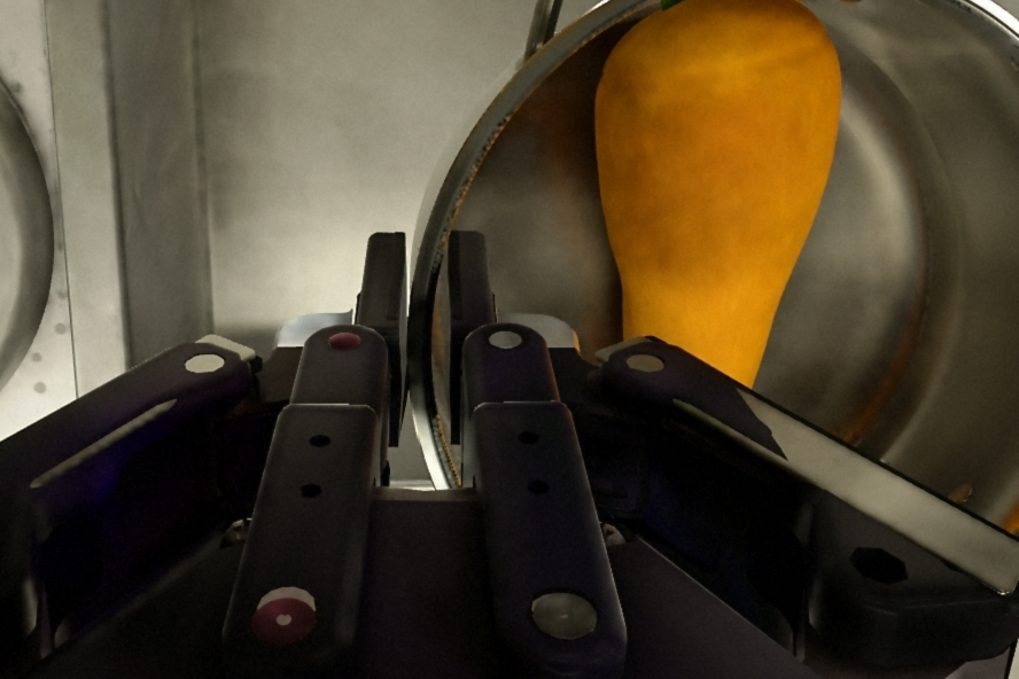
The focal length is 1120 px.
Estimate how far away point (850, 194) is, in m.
0.249
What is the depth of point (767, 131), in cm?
19.6
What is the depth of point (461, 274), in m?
0.180
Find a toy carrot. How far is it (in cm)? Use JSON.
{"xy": [751, 168], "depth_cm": 19.7}
